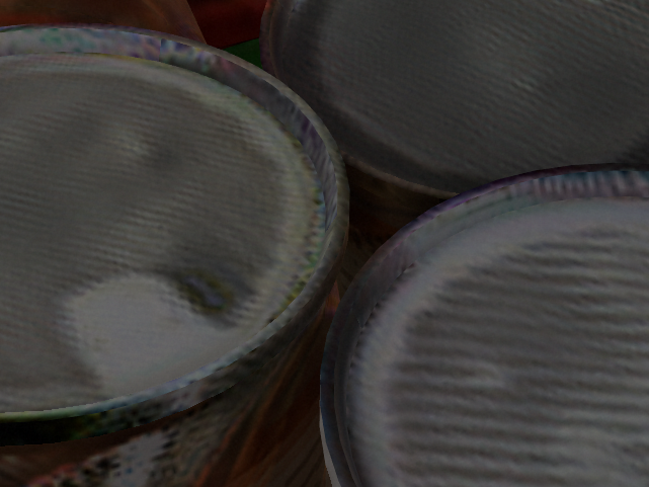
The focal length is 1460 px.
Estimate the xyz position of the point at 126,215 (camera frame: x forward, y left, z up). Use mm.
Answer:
(194, 27, 4)

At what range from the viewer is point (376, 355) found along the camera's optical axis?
0.173m

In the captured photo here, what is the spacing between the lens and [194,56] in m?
0.219

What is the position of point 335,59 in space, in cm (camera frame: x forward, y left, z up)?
(23.4, -0.2, 2.9)

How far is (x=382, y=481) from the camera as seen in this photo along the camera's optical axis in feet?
0.522

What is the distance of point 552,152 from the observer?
0.215 m

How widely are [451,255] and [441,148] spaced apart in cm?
3.4

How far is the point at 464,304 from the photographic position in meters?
0.181

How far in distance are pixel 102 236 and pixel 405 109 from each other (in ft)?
0.185

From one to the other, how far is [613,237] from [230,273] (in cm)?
4.9

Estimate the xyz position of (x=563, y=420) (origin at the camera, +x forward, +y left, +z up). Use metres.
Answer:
(0.167, -0.027, -0.020)

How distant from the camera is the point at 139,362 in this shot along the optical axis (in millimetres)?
173

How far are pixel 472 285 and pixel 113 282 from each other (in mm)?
45

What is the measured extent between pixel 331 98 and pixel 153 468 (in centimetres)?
7.5

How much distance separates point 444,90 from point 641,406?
0.073 m

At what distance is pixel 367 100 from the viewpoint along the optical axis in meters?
0.226

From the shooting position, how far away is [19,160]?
7.95 inches

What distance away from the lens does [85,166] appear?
0.201 metres
